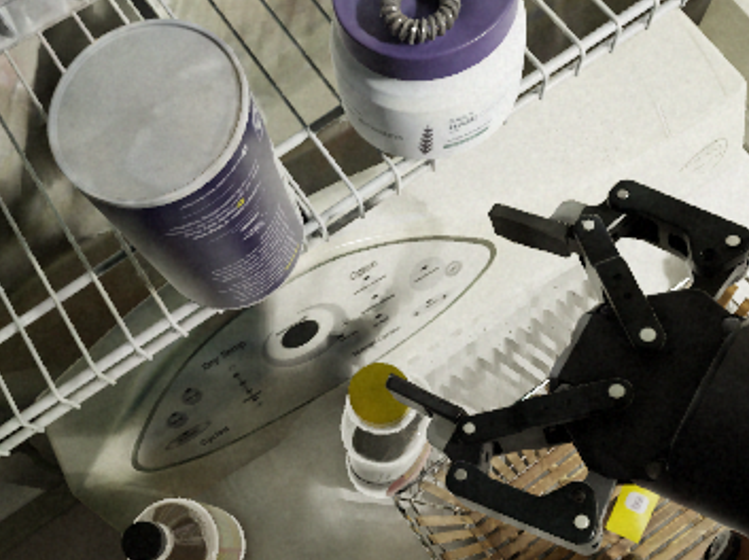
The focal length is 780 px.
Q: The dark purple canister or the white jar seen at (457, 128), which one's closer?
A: It's the dark purple canister.
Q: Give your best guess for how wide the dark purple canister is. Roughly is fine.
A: I'd say 8 cm.
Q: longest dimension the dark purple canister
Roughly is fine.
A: I make the dark purple canister about 15 cm.
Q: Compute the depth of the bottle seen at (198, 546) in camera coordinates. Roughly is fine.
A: Depth: 58 cm.
